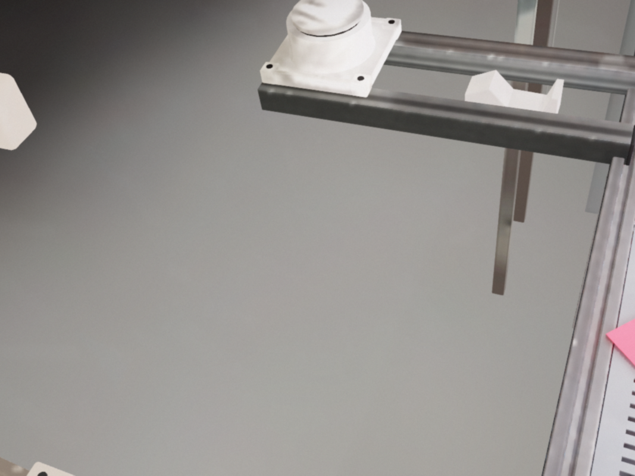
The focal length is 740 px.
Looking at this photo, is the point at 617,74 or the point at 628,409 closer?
the point at 628,409

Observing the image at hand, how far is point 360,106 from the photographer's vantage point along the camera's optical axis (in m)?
0.797

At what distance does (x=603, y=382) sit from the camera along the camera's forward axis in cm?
56.7

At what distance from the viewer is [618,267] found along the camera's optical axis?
637 millimetres

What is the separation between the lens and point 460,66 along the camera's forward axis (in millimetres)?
849

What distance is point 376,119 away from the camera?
0.804 m

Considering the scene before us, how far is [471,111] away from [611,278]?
23.1 cm

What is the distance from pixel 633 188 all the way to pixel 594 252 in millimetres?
91

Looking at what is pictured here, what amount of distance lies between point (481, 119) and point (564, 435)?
341mm

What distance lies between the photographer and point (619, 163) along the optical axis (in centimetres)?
71.8

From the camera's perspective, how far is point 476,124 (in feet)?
2.488

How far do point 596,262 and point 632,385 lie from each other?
12.0 centimetres

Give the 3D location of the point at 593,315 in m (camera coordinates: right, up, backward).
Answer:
(0.229, -0.064, -0.618)

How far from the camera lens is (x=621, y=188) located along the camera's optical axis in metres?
0.709

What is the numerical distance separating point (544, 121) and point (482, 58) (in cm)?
12.8

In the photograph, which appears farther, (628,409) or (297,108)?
(297,108)

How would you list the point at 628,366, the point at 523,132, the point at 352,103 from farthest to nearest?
the point at 352,103, the point at 523,132, the point at 628,366

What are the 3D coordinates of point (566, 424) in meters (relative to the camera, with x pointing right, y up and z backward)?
(0.184, -0.138, -0.548)

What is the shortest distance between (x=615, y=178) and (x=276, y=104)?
0.369 metres

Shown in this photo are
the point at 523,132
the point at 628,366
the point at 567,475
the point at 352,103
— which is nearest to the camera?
the point at 567,475

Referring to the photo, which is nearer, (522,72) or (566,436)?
(566,436)

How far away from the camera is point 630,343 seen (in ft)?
1.917

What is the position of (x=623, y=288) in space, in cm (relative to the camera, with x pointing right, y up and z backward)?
(25.7, -4.3, -62.4)
